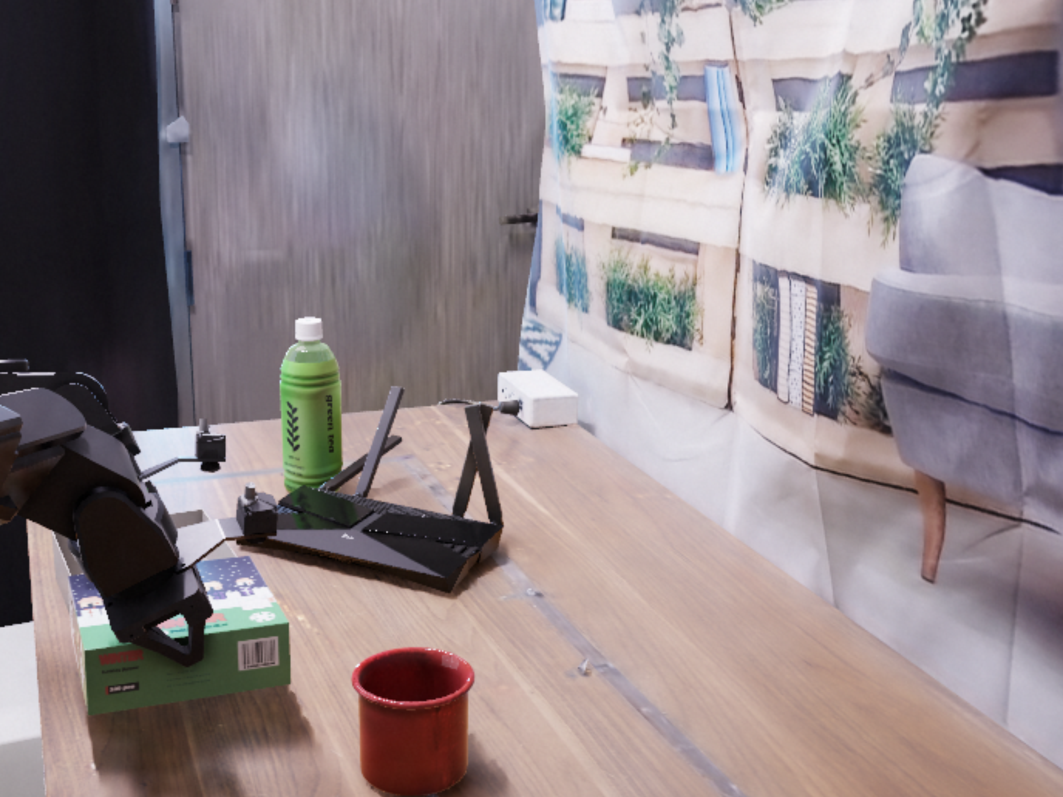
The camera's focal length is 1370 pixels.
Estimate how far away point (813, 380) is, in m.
1.30
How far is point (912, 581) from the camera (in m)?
1.23
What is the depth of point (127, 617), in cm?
95.0
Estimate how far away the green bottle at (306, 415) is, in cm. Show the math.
Physical size: about 6.9 cm
Endpoints: (281, 416), (341, 415)
Size in pixels = sqrt((341 - 281)^2 + (416 - 415)^2) = 60 px
Depth = focal length * physical size / size in pixels = 1370 * 6.9 / 60 = 157.6 cm
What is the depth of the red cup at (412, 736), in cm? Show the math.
Physical size: about 11.4 cm
Endpoints: (412, 647), (412, 795)
Size in pixels = 795 - 647 = 148 px
Depth = focal length * physical size / size in pixels = 1370 * 11.4 / 148 = 105.5 cm
